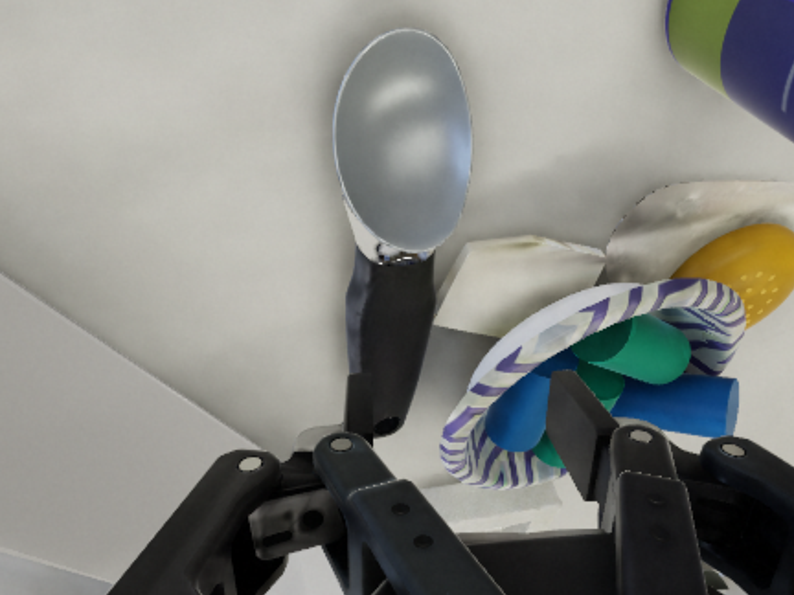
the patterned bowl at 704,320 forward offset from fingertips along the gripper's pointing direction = 7 cm
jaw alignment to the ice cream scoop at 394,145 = left 2 cm, then up 7 cm
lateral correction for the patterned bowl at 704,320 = right
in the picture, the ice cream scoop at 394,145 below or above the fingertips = above
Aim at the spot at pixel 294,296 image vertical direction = up
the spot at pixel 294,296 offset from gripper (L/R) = left 6 cm
